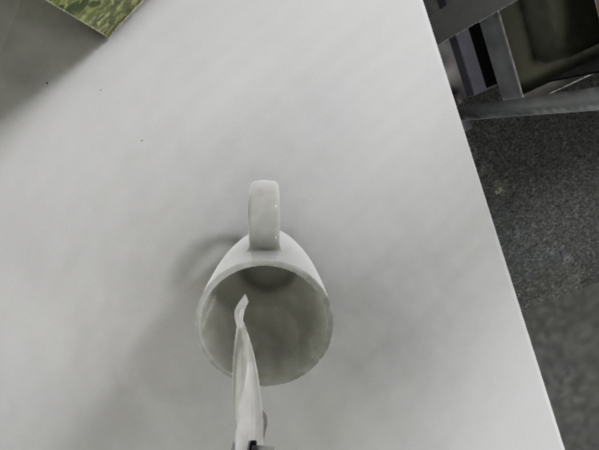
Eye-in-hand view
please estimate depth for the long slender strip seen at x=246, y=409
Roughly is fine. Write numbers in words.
nine centimetres
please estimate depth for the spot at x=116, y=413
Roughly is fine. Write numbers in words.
thirty centimetres
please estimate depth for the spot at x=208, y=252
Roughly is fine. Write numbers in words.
twenty-seven centimetres
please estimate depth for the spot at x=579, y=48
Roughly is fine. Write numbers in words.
eighty-four centimetres
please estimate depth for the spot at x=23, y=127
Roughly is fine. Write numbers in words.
twenty-four centimetres
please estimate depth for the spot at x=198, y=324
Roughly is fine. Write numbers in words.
seventeen centimetres
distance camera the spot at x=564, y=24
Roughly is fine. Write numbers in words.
eighty-three centimetres
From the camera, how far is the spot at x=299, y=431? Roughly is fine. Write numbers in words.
thirty-two centimetres
